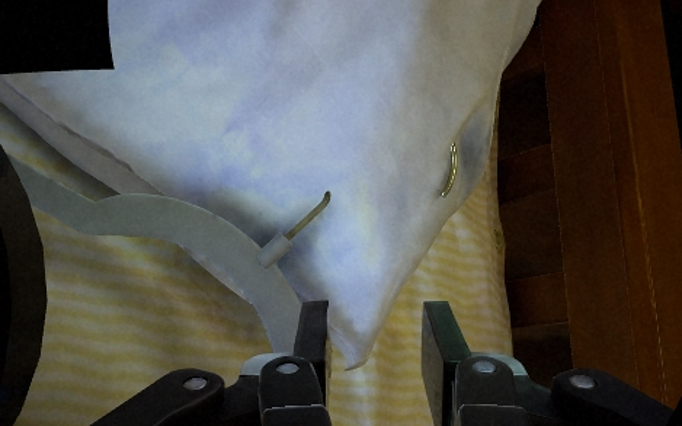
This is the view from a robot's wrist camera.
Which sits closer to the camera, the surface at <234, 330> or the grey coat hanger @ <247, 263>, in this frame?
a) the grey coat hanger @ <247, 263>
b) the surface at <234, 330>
a) the grey coat hanger @ <247, 263>

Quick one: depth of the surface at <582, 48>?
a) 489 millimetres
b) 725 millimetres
a) 489 millimetres

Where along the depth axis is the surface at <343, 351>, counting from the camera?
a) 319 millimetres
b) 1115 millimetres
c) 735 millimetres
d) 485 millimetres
a) 319 millimetres

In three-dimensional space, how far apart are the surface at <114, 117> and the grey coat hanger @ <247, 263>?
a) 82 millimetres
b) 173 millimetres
a) 82 millimetres

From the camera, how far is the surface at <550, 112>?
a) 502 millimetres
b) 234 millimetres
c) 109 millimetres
a) 502 millimetres

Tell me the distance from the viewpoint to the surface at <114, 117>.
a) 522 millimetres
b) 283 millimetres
b) 283 millimetres

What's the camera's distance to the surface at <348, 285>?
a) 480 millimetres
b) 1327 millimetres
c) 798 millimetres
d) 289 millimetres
d) 289 millimetres

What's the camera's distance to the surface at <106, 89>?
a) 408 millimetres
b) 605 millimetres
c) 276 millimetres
c) 276 millimetres

